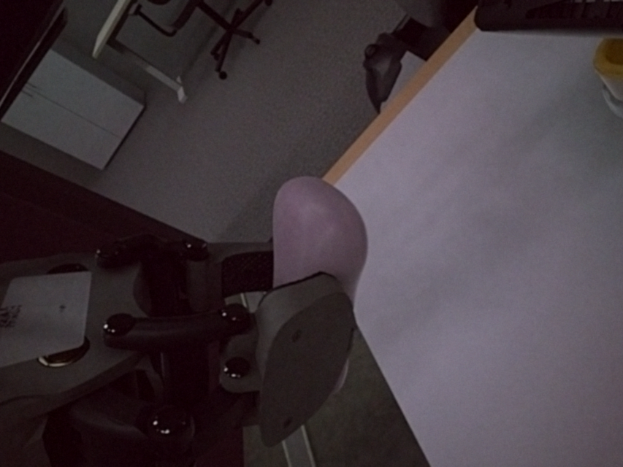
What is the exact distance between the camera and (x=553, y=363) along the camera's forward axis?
25.2 centimetres

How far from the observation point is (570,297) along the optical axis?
26.0 cm

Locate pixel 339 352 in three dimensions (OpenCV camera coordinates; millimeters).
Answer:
(10, 44, 152)

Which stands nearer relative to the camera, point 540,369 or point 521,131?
point 540,369

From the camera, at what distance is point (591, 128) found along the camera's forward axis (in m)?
0.292

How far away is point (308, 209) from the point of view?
5.64 inches

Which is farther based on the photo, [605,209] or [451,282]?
[451,282]

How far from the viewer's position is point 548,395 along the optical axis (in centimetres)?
24.8

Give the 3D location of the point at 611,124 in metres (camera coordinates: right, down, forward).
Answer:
(0.201, -0.073, 0.284)

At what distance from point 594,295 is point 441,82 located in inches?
9.80

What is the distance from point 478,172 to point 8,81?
328 mm

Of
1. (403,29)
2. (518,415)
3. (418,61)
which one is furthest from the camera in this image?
(403,29)

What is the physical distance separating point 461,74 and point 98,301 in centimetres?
38.2

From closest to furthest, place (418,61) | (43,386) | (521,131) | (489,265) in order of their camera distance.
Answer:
1. (43,386)
2. (489,265)
3. (521,131)
4. (418,61)

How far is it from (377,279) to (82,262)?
26.6 cm

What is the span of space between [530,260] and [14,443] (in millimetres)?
293

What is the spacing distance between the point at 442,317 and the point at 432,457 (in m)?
0.096

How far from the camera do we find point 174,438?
0.102 meters

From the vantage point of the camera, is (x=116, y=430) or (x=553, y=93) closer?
(x=116, y=430)

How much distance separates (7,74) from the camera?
0.079 m

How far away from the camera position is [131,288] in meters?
0.138

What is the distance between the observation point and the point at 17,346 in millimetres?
111

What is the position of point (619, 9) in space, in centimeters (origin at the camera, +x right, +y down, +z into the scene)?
(9.2, -6.7, 12.6)
